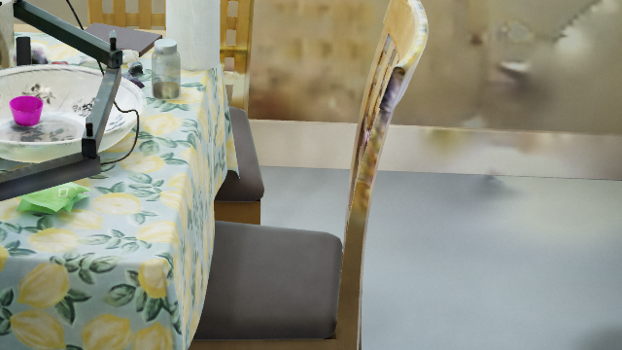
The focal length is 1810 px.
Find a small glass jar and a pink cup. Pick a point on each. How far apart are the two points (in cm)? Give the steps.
Small glass jar: pixel (164, 75), depth: about 324.0 cm
Pink cup: pixel (27, 117), depth: about 310.6 cm
Gap in the image plane: about 23.8 cm
Depth gap = 324.0 - 310.6 = 13.4 cm
Total distance = sqrt(gap in the image plane^2 + depth gap^2) = sqrt(23.8^2 + 13.4^2) = 27.3 cm
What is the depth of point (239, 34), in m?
3.98
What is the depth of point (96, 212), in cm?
287.0
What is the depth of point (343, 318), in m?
3.19
